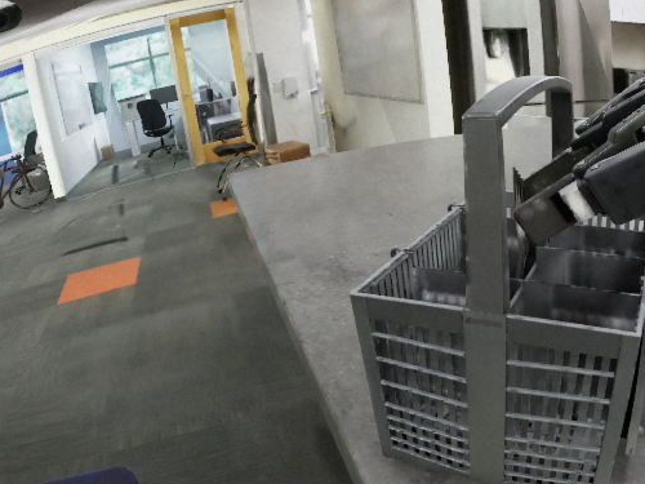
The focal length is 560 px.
The distance between the camera and point (634, 98) comes out to 0.25 metres.
Going straight from point (116, 460) to the grey cutlery basket @ (498, 328) covers 1.94 metres.
The estimated depth of the grey cutlery basket @ (498, 328) from the camera is 0.25 metres.
Along the camera's viewing axis, point (116, 460) is 1.83 metres out.
Of point (382, 231) and point (330, 420), the one nearer the lens is point (330, 420).
